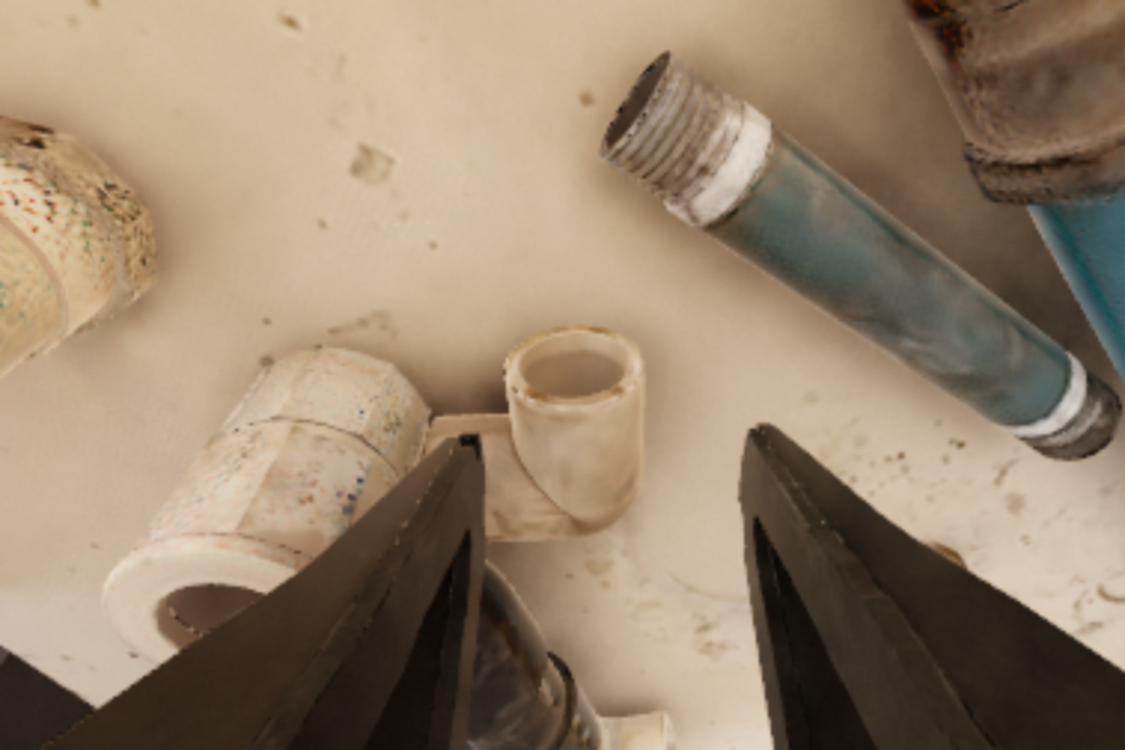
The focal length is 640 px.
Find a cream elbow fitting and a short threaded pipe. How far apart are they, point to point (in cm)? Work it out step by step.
Cream elbow fitting: at (590, 438), depth ≈ 11.9 cm
Short threaded pipe: at (694, 129), depth ≈ 9.6 cm
Gap in the image plane ≈ 5.3 cm
Depth gap = 11.9 − 9.6 = 2.3 cm
Distance = √(gap in the image plane² + depth gap²) = √(5.3² + 2.3²) = 5.8 cm
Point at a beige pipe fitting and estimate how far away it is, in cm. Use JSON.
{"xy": [379, 418], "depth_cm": 12.9}
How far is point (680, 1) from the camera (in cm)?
10.4
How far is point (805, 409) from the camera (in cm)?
15.3
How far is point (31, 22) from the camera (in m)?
0.10
